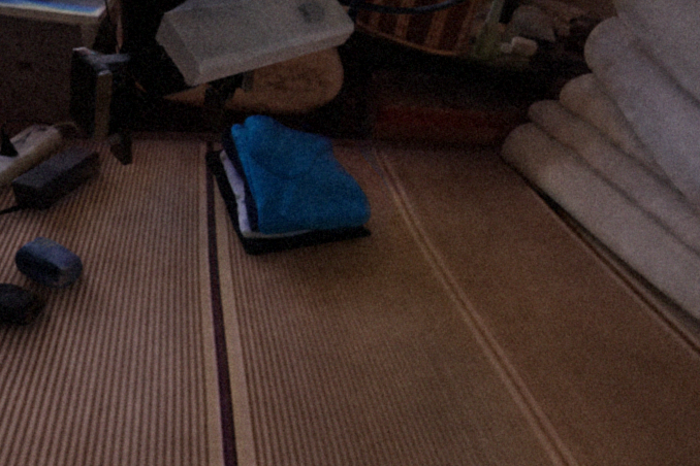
Between the blue rolled socks @ <33, 264> and the dark rectangular box @ <62, 180>, which is nearer the lens? Tell me briefly.
The blue rolled socks, it seems.
Hey, how wide's the dark rectangular box @ <62, 180>? Tell me briefly.
I'd put it at 67 mm.
What length does the blue rolled socks @ <33, 264> have? Tell me briefly.
Maybe 83 mm.
